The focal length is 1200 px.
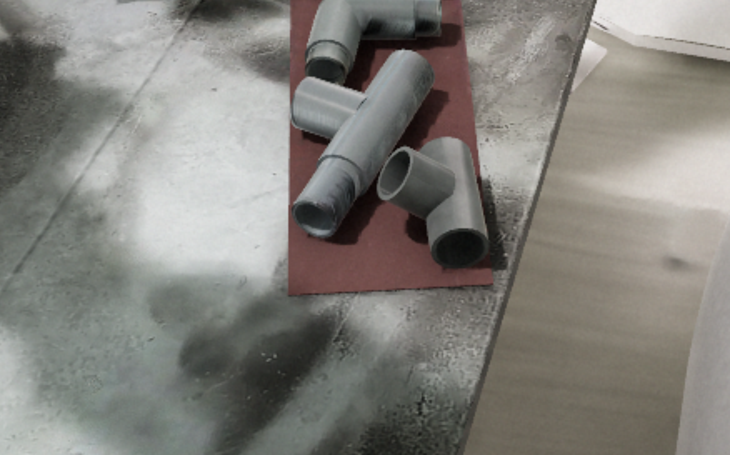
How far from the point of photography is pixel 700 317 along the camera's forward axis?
609 millimetres

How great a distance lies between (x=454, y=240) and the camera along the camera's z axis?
1.856 feet

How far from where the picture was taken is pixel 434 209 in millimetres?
552

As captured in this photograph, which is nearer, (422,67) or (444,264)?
(444,264)

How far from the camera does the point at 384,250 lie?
568 millimetres

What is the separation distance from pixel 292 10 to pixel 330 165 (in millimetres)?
169

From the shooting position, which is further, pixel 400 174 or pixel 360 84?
pixel 360 84

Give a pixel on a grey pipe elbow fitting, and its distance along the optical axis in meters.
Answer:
[337, 35], 0.645 meters

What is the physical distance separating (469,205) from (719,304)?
0.13 metres

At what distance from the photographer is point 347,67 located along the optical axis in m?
0.64

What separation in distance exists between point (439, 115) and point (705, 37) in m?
0.50

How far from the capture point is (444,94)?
64.6 cm

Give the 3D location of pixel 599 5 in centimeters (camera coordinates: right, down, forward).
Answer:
(21.5, -20.4, 109.7)

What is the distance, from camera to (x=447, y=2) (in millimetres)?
705

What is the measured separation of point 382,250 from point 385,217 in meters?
0.02

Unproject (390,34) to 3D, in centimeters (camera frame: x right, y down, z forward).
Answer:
(1.4, -10.7, 66.8)

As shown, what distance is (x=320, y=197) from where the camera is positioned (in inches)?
22.04

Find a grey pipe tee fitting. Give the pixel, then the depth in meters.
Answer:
(435,169), 0.550 meters

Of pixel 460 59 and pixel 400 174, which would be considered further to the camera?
pixel 460 59
